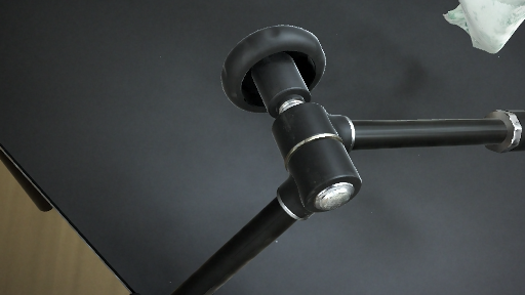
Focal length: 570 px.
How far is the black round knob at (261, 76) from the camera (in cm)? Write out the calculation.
Real span ≈ 7.0 cm
Endpoints: (225, 94), (321, 47)
Span in the image = √((321 - 225)² + (94 - 47)²) = 107 px
Depth = focal length · real span / span in the image = 570 · 7.0 / 107 = 37.3 cm
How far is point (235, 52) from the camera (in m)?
0.36
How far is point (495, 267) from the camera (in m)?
0.56
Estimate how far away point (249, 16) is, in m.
0.66
